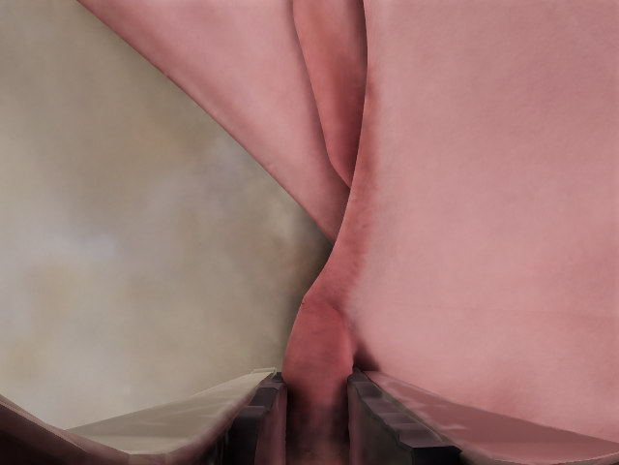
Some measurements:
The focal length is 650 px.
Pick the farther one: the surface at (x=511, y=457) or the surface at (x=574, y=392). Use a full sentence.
Of the surface at (x=511, y=457) and the surface at (x=574, y=392), the more distant from the viewpoint is the surface at (x=574, y=392).
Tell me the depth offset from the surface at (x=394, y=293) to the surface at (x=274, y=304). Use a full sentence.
The difference in camera distance, the surface at (x=274, y=304) minus the surface at (x=394, y=293), is 0.022 meters.
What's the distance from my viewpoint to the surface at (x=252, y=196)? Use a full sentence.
The depth of the surface at (x=252, y=196) is 0.113 meters.
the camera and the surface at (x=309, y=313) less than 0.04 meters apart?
no
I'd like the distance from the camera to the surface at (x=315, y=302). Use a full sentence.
The z-distance from the camera to the surface at (x=315, y=302) is 0.098 meters.
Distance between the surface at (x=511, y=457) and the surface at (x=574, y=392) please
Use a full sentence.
Measured point to point, the surface at (x=511, y=457) and the surface at (x=574, y=392) are 0.070 meters apart.
